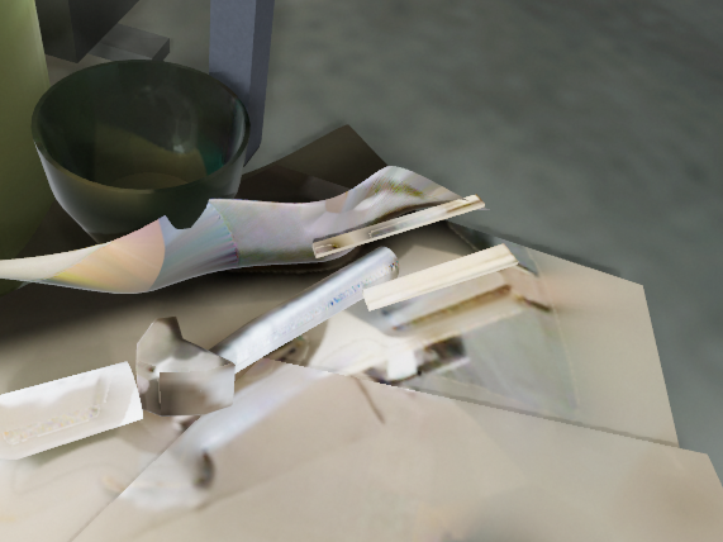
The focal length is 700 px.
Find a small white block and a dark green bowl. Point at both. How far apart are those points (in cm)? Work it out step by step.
Small white block: at (25, 410), depth ≈ 46.8 cm
Dark green bowl: at (106, 115), depth ≈ 59.0 cm
Difference across the image ≈ 22.9 cm
Depth difference = 59.0 - 46.8 = 12.2 cm
Distance = √(difference across the image² + depth difference²) = √(22.9² + 12.2²) = 25.9 cm
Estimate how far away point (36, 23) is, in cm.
51.5
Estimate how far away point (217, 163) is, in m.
0.596
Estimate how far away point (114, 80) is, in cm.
57.9
